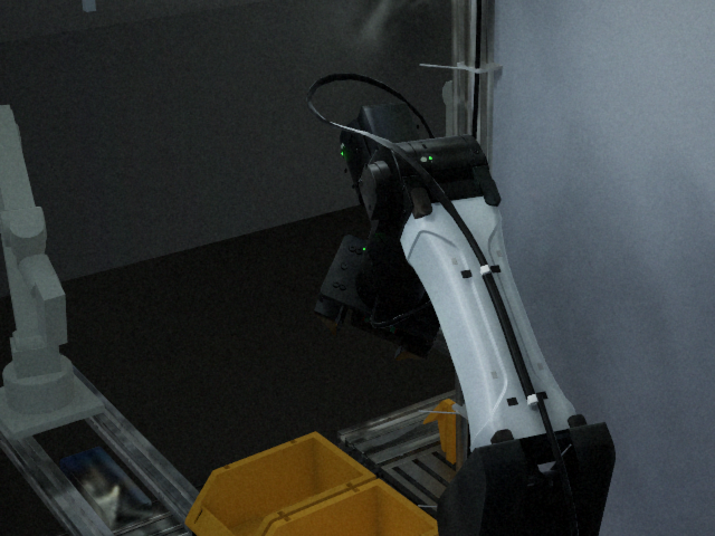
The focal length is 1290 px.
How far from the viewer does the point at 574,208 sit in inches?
44.62

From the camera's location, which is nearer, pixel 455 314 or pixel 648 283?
pixel 455 314

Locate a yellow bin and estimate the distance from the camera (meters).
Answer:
(318, 477), 1.520 meters

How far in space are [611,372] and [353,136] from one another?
32.9 cm

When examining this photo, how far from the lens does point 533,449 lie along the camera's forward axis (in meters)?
0.841

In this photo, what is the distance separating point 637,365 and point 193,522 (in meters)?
0.565

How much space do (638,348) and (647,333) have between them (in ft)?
0.067

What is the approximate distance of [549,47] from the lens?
1.111 meters

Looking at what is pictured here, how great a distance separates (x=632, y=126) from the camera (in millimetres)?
1050

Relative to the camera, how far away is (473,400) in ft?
2.786

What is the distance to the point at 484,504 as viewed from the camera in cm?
80.2

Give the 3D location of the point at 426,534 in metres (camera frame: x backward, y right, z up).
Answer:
(-1.328, 0.071, -0.274)

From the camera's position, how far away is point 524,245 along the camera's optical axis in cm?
120.5

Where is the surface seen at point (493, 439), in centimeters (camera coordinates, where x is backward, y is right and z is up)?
(-81.1, 8.5, -10.8)

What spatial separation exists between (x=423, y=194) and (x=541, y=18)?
11.77 inches

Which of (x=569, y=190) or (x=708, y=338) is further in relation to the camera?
(x=569, y=190)

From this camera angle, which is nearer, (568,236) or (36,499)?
(568,236)

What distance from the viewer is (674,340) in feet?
3.506
